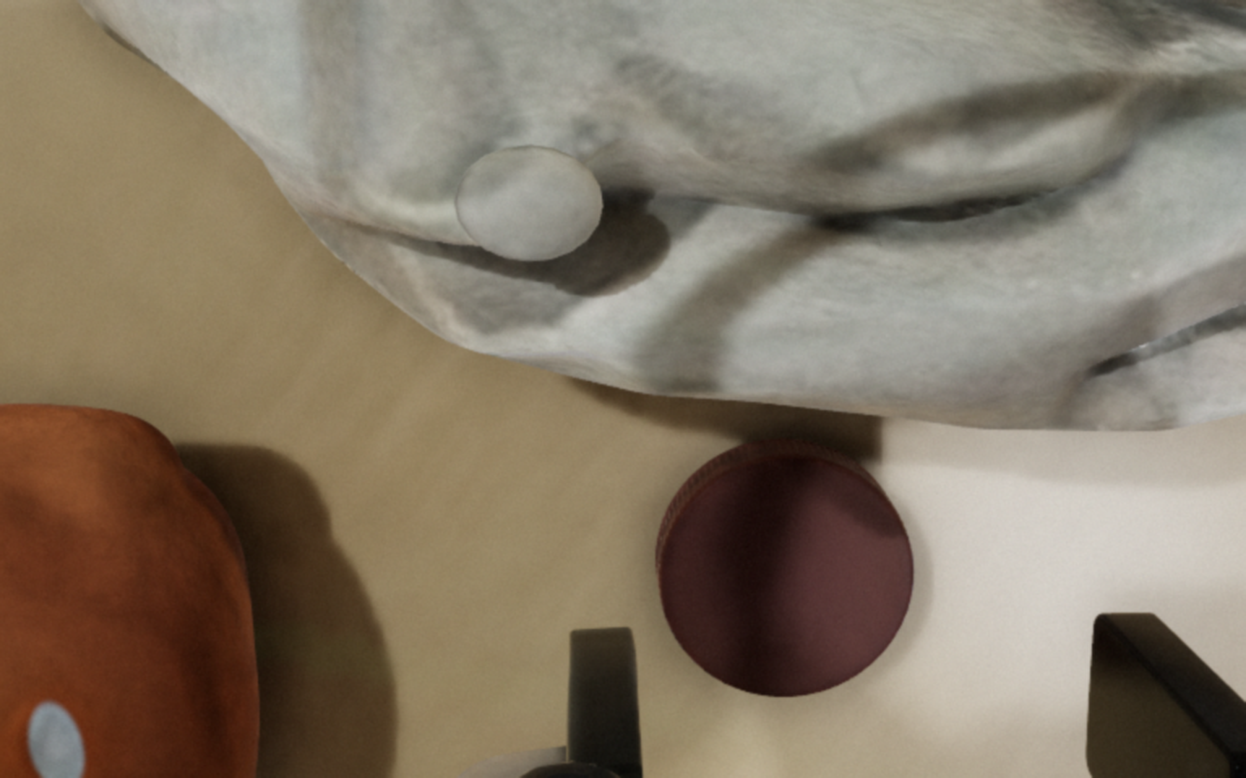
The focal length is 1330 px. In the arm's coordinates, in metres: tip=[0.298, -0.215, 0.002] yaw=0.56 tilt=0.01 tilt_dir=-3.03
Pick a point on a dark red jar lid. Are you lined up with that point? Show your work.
Dark red jar lid: at (781, 603)
Where the gripper would land: (803, 568)
Error right in the picture ≈ -0.004 m
Error up in the picture ≈ -0.006 m
Picture right, in the arm's axes = (cos(yaw), sin(yaw)) = (cos(0.56), sin(0.56)) = (0.847, 0.531)
Picture up, in the arm's axes = (-sin(yaw), cos(yaw)) = (-0.531, 0.847)
Move = error right × picture right + error up × picture up = -0.004 × (0.847, 0.531) + (-0.006) × (-0.531, 0.847) = (0.000, -0.007) m
Target = tip + move = (0.298, -0.215) + (0.000, -0.007) = (0.298, -0.222) m
Length of the move = √(0.000² + (-0.007)²) = 0.007 m
Lined up (within 0.02 m)? 0.007 < 0.02, so yes
